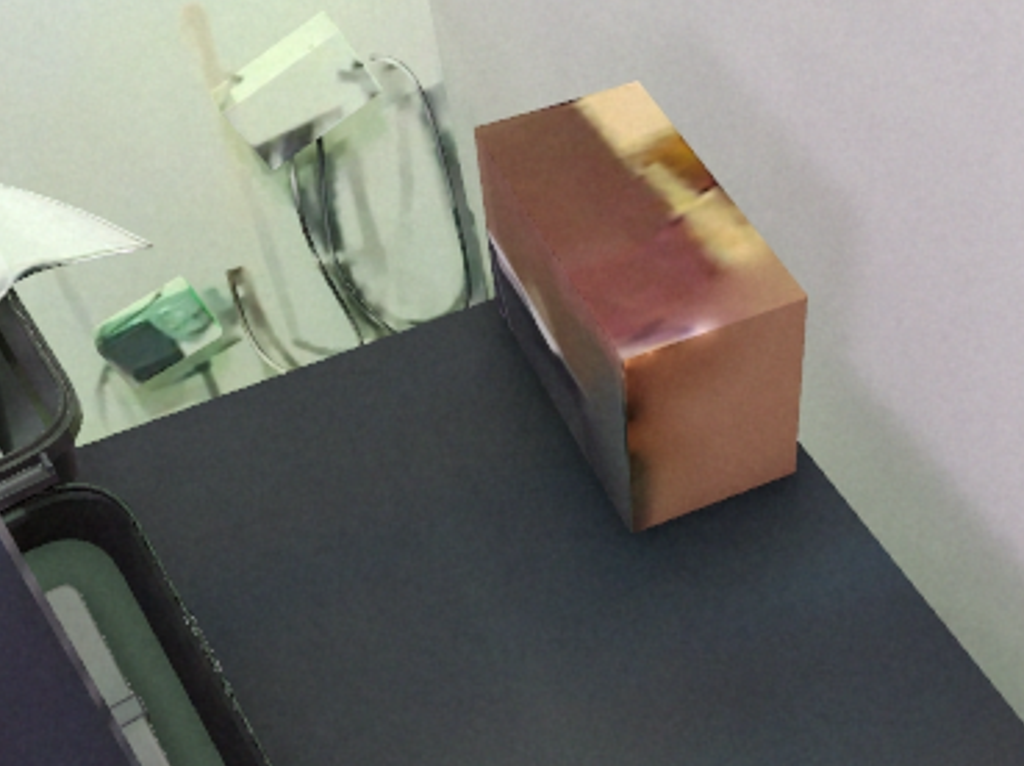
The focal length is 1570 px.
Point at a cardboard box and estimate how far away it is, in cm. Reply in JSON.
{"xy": [656, 315], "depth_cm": 76.0}
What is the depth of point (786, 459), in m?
0.85
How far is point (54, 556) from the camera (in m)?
0.69
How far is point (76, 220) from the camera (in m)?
0.78
